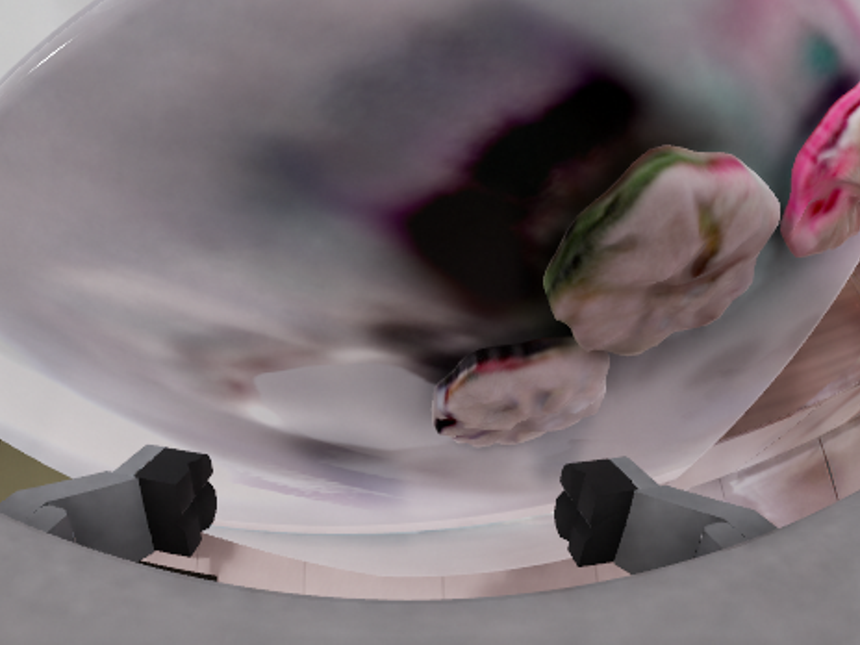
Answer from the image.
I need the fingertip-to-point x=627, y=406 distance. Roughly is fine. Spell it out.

Seven inches

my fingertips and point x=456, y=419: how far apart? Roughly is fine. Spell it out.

Three inches

